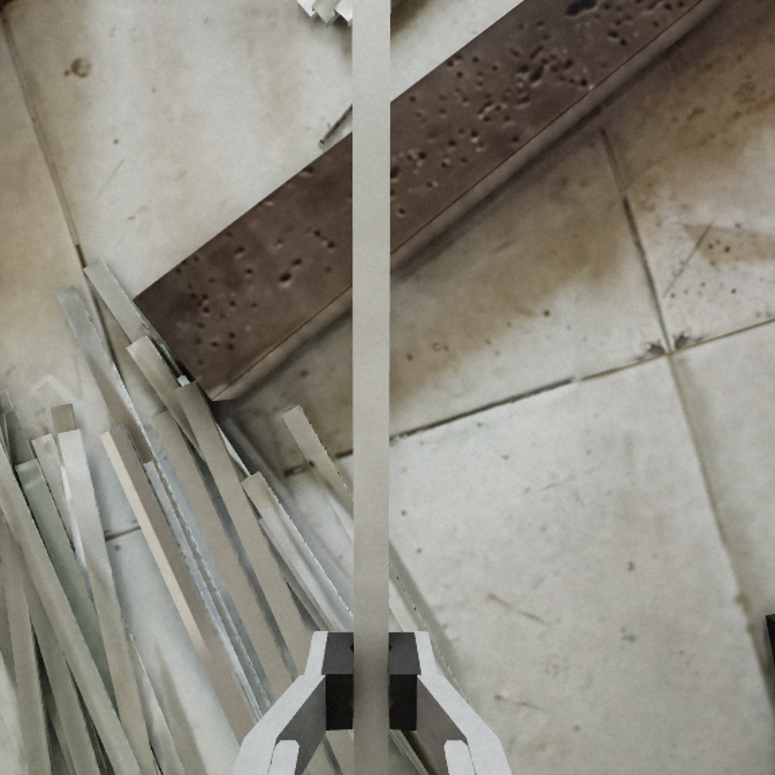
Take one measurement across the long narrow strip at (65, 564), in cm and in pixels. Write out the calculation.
Physical size ≈ 13.2 cm
Opposite edges: (26, 463), (114, 687)
Size in the image = √((114 - 26)² + (687 - 463)²) = 241 px
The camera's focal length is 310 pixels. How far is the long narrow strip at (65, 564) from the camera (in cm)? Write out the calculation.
Distance = focal length × physical size / size in the image = 310 × 13.2 / 241 = 17.0 cm
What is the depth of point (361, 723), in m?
0.101
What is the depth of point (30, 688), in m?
0.167
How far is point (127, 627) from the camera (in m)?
0.175
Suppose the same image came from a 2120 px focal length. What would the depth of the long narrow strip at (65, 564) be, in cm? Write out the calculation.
Distance = focal length × physical size / size in the image = 2120 × 13.2 / 241 = 116.1 cm
